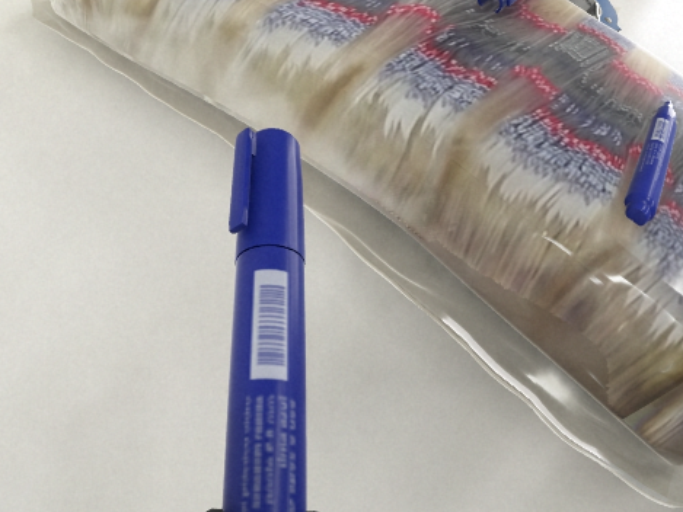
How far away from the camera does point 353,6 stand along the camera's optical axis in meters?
0.312

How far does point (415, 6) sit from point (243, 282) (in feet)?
0.861

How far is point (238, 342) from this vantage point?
114 mm

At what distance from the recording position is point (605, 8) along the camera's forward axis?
19.22 inches

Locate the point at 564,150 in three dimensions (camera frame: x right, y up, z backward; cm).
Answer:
(11.0, 5.3, -25.4)

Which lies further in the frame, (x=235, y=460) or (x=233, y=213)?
(x=233, y=213)

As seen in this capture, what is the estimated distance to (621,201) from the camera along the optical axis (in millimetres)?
240

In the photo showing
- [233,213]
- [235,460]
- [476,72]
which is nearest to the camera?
[235,460]

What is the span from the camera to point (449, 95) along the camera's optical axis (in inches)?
10.73

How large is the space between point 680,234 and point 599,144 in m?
0.061

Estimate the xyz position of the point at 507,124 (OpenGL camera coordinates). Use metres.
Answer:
(0.083, 0.066, -0.262)

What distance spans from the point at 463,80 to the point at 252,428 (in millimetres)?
235

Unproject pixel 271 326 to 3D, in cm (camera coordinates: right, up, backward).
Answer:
(-1.5, -1.5, -11.4)

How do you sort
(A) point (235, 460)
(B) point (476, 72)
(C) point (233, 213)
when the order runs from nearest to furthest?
(A) point (235, 460), (C) point (233, 213), (B) point (476, 72)

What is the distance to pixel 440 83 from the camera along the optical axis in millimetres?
277

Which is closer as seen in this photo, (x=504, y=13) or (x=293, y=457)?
(x=293, y=457)

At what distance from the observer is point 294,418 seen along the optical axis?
10.5 centimetres

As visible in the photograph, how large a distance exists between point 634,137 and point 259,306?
0.816 ft

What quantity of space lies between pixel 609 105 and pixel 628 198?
0.253 feet

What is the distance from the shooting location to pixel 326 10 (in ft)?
1.005

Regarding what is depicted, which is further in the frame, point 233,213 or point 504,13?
point 504,13

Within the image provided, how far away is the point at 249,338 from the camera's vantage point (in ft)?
0.369
